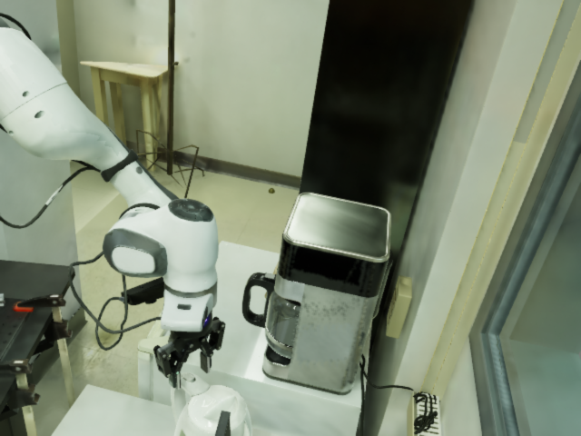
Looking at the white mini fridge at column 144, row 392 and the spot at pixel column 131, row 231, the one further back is the white mini fridge at column 144, row 392.
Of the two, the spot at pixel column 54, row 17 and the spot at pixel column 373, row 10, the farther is the spot at pixel column 54, row 17.
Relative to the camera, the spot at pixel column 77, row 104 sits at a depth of 783 millimeters.
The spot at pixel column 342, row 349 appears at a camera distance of 1060 millimeters.
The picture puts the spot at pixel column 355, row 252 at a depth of 952 millimeters.
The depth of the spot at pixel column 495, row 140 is 862 millimeters.
